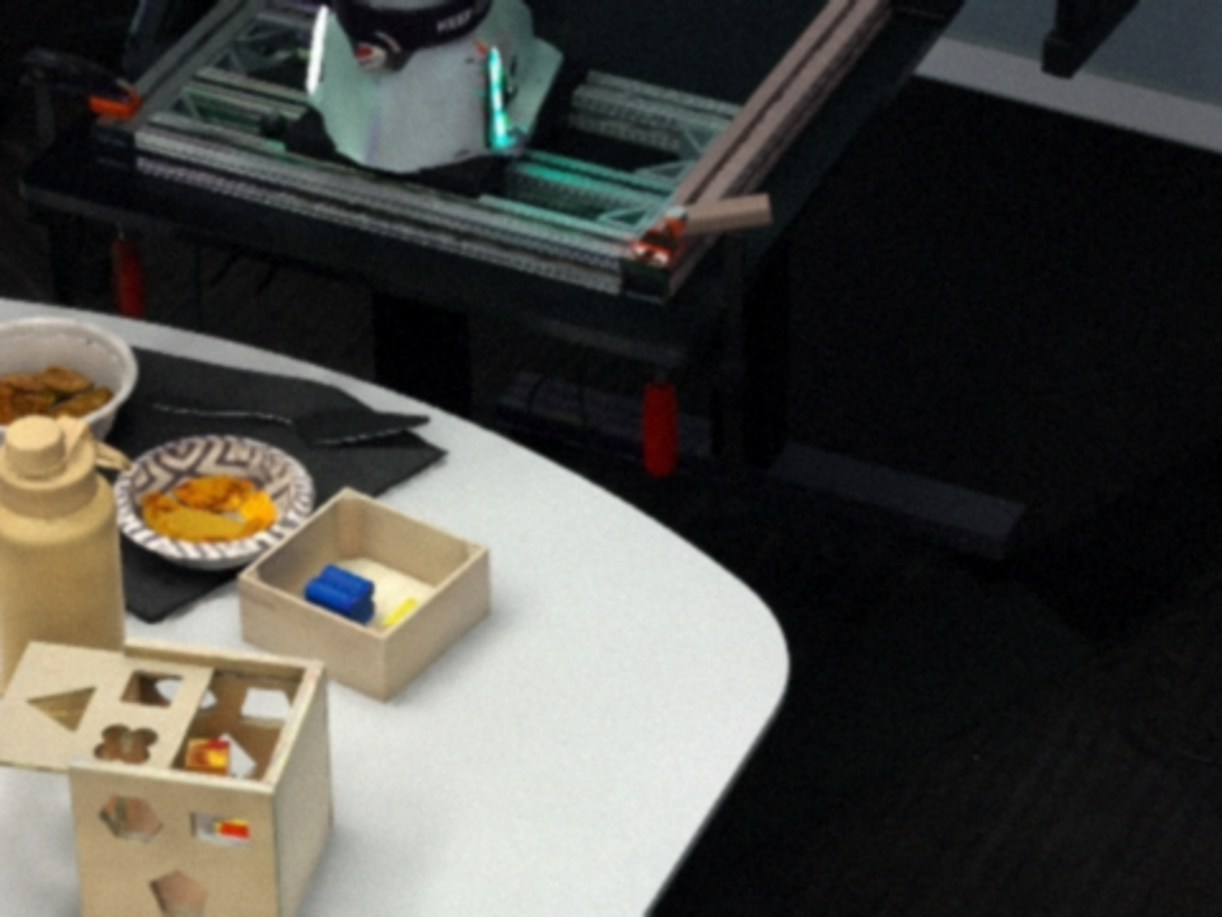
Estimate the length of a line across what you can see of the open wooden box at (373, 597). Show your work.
Physical size ≈ 15.5 cm
Opposite edges: (267, 550), (462, 636)
Size in the image = √((462 − 267)² + (636 − 550)²) = 213 px
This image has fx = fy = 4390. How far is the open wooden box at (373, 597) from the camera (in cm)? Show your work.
Depth = focal length × physical size / size in the image = 4390 × 15.5 / 213 = 319.5 cm
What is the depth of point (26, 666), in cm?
297.4
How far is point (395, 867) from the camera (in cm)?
300.6
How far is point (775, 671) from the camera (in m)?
3.181
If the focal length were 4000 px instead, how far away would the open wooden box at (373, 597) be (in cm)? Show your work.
Depth = focal length × physical size / size in the image = 4000 × 15.5 / 213 = 291.1 cm
